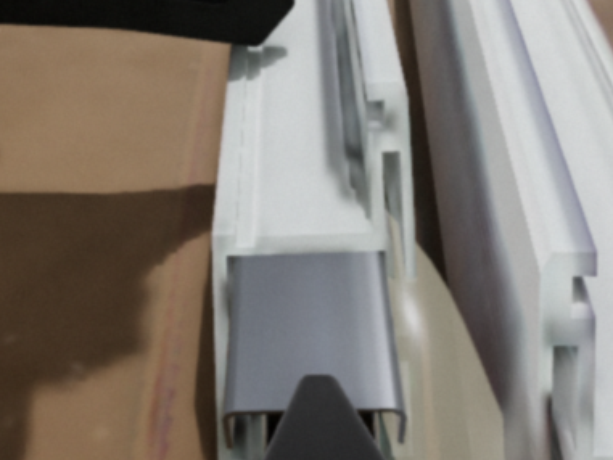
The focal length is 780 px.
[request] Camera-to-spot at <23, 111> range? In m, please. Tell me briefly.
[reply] Roughly 0.225 m from the viewpoint.
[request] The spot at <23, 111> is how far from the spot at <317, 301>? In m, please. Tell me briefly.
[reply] They're about 0.138 m apart.
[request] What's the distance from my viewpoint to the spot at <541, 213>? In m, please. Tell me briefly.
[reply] It's about 0.108 m away.
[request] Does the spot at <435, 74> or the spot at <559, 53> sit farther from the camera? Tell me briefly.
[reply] The farther one is the spot at <435, 74>.
